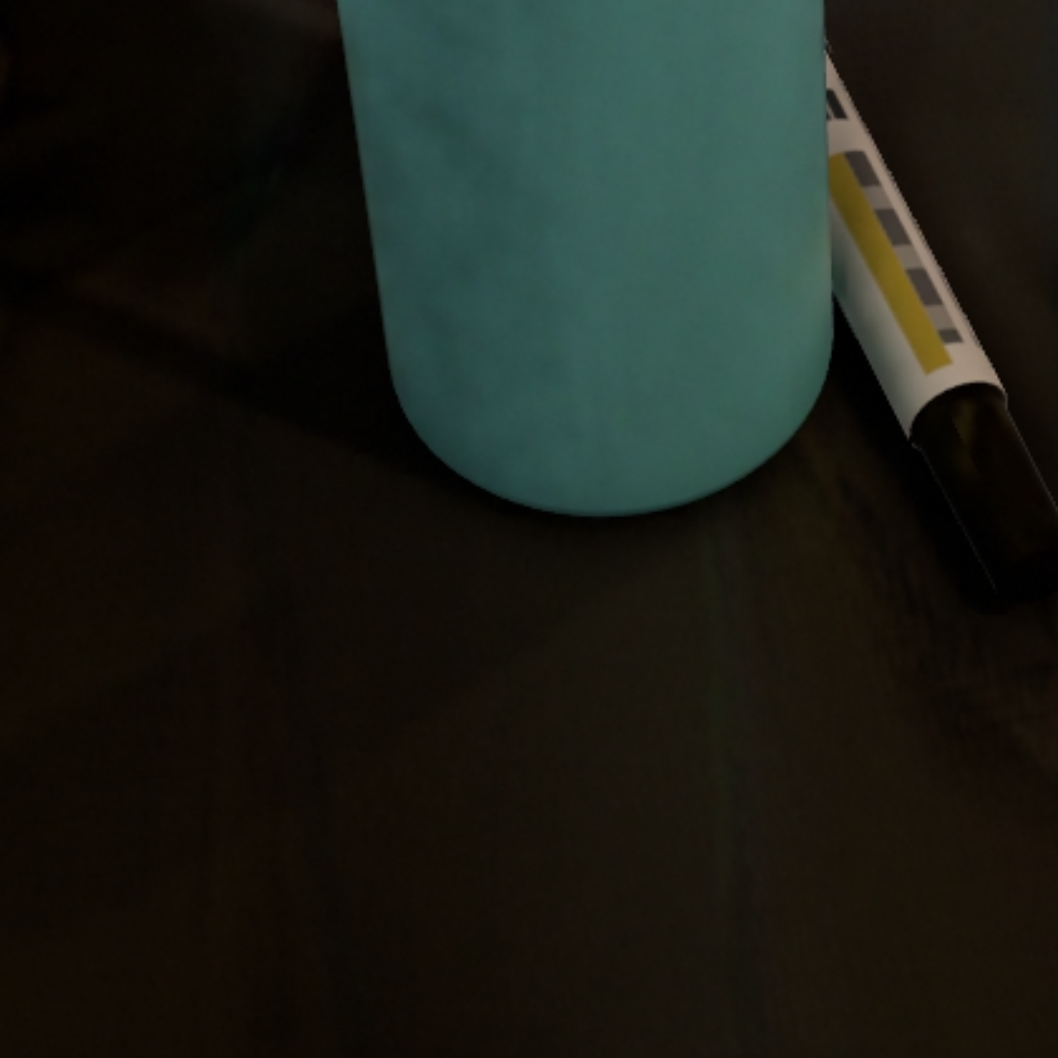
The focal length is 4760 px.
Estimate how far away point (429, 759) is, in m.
0.700
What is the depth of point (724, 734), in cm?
70.2
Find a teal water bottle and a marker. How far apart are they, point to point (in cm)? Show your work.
Teal water bottle: at (671, 26), depth ≈ 64.4 cm
Marker: at (961, 389), depth ≈ 72.0 cm
Gap in the image plane ≈ 6.4 cm
Depth gap = 72.0 - 64.4 = 7.6 cm
Total distance = √(gap in the image plane² + depth gap²) = √(6.4² + 7.6²) = 9.9 cm
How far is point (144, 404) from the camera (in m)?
0.744
